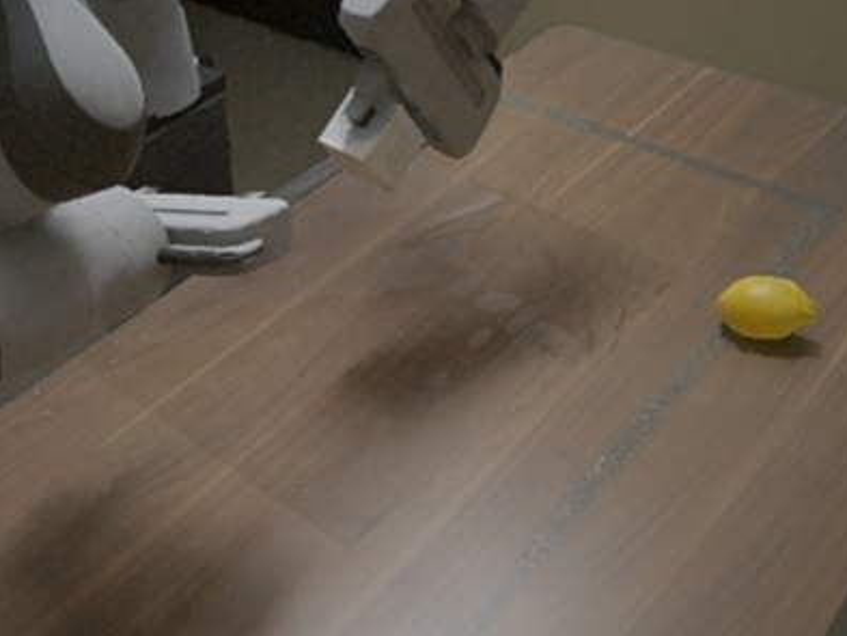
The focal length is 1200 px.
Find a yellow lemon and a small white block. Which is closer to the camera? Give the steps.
Yellow lemon: pixel (742, 302), depth ~ 108.2 cm
Small white block: pixel (384, 143), depth ~ 95.3 cm
Comparison: 95.3 < 108.2
Closer to the camera: small white block
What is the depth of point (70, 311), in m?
0.705
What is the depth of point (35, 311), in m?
0.681
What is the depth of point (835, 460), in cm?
99.7
